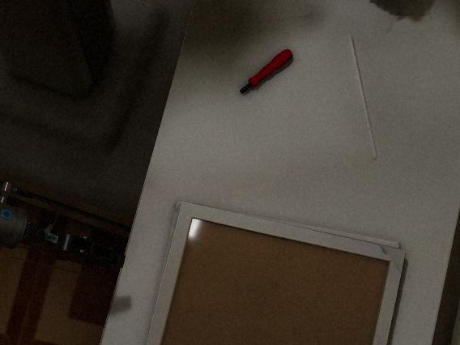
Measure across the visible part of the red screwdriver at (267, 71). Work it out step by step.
Real size ≈ 9.8 cm
Edge pixels: (242, 93), (291, 51)
Size in pixels = sqrt((291 - 242)^2 + (93 - 51)^2) = 65 px
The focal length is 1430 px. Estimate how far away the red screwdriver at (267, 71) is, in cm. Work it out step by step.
Distance from the camera = focal length * real size / size in pixels = 1430 * 9.8 / 65 = 215.6 cm
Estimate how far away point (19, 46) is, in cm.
245.8
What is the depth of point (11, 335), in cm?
284.6
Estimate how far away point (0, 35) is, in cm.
243.7
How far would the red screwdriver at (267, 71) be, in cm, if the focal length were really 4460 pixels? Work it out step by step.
Distance from the camera = focal length * real size / size in pixels = 4460 * 9.8 / 65 = 672.4 cm
